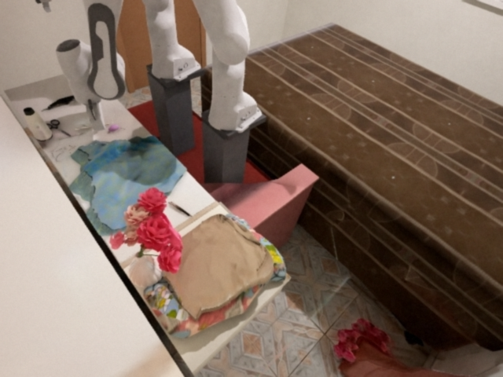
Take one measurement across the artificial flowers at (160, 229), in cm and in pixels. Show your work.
True span: about 13.2 cm
Opposite edges: (124, 214), (181, 238)
Span in the image = sqrt((181 - 124)^2 + (238 - 214)^2) = 62 px
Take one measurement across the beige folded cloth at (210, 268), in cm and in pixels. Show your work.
True span: about 23.7 cm
Opposite edges: (175, 293), (255, 237)
Span in the image = sqrt((255 - 175)^2 + (293 - 237)^2) = 98 px
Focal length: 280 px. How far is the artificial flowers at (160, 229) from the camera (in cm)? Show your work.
Depth = focal length * true span / span in the image = 280 * 13.2 / 62 = 59.6 cm
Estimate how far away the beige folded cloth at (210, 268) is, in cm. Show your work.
Depth = focal length * true span / span in the image = 280 * 23.7 / 98 = 67.7 cm
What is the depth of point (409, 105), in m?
1.691
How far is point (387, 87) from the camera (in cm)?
179.4
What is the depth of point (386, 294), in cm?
145.9
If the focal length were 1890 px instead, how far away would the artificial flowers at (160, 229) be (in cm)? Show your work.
Depth = focal length * true span / span in the image = 1890 * 13.2 / 62 = 402.4 cm
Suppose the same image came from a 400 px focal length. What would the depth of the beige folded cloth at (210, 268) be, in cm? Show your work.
Depth = focal length * true span / span in the image = 400 * 23.7 / 98 = 96.7 cm
